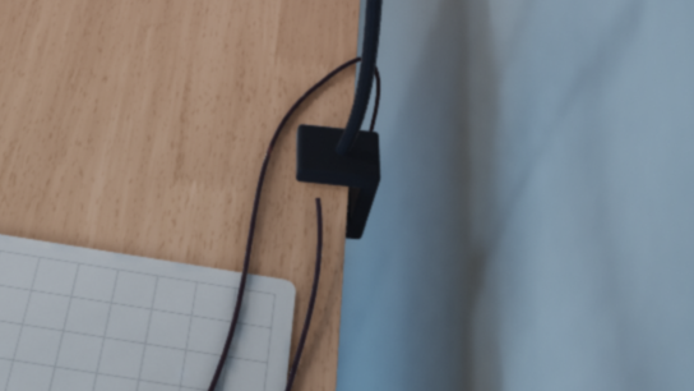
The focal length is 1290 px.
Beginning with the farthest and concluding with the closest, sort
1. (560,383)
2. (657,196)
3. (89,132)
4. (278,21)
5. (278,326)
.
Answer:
(278,21) > (89,132) > (278,326) > (560,383) > (657,196)

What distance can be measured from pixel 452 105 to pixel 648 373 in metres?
0.59

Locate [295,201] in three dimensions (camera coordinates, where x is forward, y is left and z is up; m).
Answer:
(0.883, 0.035, -0.004)

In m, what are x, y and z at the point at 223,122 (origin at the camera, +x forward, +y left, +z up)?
(0.914, 0.087, 0.052)

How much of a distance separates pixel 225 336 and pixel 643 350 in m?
0.28

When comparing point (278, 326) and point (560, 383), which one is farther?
point (278, 326)

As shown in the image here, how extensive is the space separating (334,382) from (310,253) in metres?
0.10

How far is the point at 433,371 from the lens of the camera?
3.552ft

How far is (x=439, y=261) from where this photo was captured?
1.13 meters

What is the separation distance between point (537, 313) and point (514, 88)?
20.9cm

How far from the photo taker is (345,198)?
35.12 inches

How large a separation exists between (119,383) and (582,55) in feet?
1.12

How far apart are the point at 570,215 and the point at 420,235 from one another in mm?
473

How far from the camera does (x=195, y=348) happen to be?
79.6 centimetres

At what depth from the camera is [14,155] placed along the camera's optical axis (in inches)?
33.97

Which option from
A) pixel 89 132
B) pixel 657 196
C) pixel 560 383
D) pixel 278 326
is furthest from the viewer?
pixel 89 132

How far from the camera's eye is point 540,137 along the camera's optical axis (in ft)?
2.82

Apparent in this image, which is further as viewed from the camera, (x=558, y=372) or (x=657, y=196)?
(x=558, y=372)

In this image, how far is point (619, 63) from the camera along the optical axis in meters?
0.72

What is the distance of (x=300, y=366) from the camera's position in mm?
805

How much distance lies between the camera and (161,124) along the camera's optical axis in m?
0.90

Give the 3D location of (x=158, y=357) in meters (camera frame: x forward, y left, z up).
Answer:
(0.787, 0.115, -0.099)

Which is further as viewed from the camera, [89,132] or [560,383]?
[89,132]
